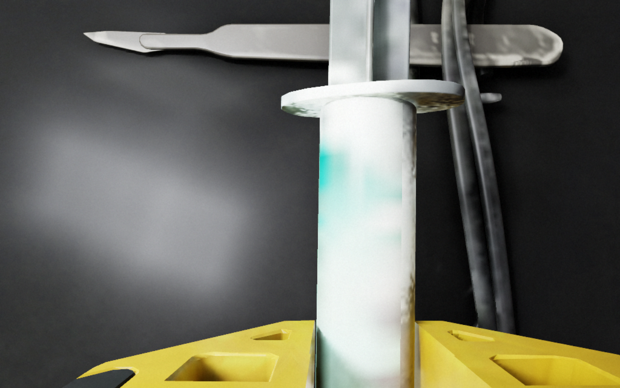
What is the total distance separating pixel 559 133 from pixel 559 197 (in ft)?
0.065

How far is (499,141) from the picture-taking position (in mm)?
131

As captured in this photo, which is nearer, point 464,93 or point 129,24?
point 464,93

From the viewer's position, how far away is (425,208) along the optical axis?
0.414 feet

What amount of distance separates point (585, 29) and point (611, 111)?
0.093 feet

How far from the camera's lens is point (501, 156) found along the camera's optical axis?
0.130 metres

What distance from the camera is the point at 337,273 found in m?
0.068

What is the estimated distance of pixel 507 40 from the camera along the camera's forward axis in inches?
4.89

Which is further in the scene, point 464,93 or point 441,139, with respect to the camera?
point 441,139

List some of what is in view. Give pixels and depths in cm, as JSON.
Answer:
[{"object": "steel tweezers", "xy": [455, 28], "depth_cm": 12.3}, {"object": "steel scalpel", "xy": [292, 40], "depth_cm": 12.9}, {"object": "syringe", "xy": [369, 154], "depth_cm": 6.7}]

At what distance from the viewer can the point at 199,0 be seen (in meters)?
0.139

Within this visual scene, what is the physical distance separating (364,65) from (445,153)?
0.064 meters

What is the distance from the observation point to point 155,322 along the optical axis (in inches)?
4.70

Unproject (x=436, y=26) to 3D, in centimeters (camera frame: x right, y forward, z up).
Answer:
(3.7, 12.6, 4.9)

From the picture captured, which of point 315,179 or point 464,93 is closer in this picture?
point 464,93

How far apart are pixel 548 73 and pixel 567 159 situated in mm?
28

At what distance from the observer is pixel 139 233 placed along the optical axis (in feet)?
0.407

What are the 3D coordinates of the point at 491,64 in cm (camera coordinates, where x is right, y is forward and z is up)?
(5.2, 12.4, 3.7)
